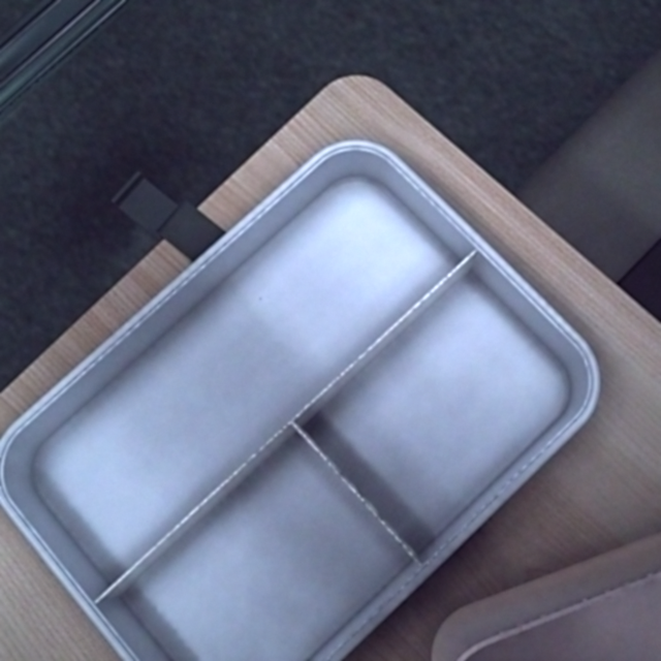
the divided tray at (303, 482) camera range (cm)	36.3
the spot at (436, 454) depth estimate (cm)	36.1
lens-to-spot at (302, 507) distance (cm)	36.1
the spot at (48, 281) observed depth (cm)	106.7
